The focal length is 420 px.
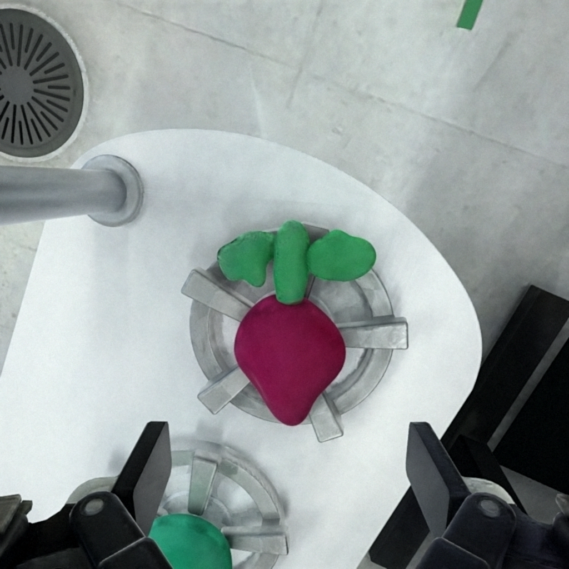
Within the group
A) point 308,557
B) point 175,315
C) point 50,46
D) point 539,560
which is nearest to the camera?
point 539,560

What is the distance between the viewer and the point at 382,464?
29.7cm

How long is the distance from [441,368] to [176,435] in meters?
0.192

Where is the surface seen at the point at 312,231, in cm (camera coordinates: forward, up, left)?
(23.6, 2.9, -1.5)

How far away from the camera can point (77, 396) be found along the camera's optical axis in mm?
310

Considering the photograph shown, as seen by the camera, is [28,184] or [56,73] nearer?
[28,184]

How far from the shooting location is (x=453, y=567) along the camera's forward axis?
87 millimetres

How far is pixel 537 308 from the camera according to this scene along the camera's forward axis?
668 mm

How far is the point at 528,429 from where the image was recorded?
2.328 ft

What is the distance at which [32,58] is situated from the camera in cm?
68.5

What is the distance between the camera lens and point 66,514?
11.2 cm

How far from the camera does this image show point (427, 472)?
0.134m

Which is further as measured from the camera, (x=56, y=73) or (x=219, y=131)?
(x=56, y=73)

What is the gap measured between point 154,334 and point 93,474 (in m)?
0.130

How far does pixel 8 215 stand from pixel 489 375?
719 mm

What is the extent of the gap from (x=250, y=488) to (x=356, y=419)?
9.0cm

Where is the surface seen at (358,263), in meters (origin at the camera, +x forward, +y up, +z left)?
(0.217, 0.011, -0.038)
